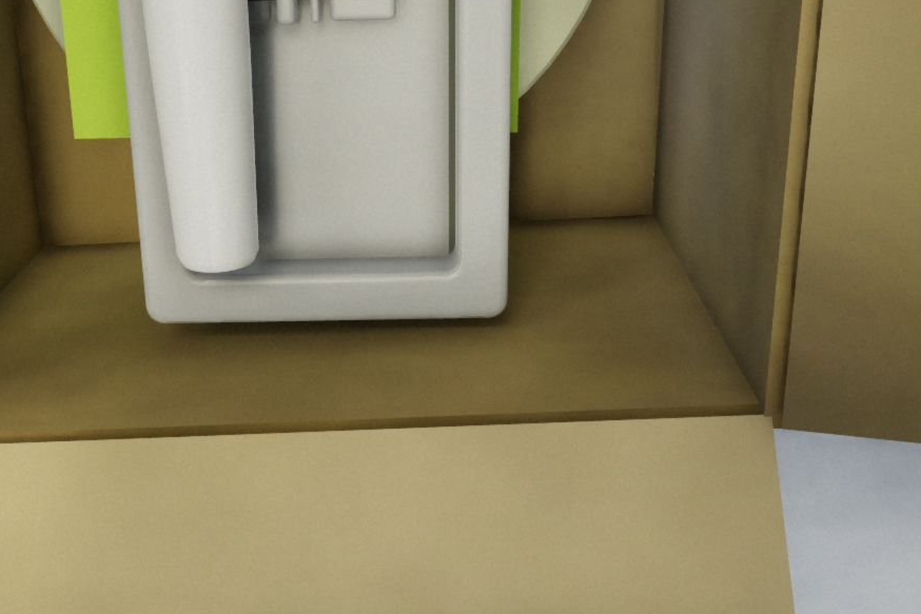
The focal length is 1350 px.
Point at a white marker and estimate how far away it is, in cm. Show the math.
Pixel: (213, 64)
Edges: (152, 81), (251, 73)
Size in the image = √((251 - 152)² + (81 - 73)²) = 99 px
True size ≈ 1.4 cm
Distance from the camera = focal length × true size / size in the image = 1350 × 1.4 / 99 = 19.1 cm
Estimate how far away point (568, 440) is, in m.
0.18
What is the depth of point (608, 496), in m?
0.18
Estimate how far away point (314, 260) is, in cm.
22.1
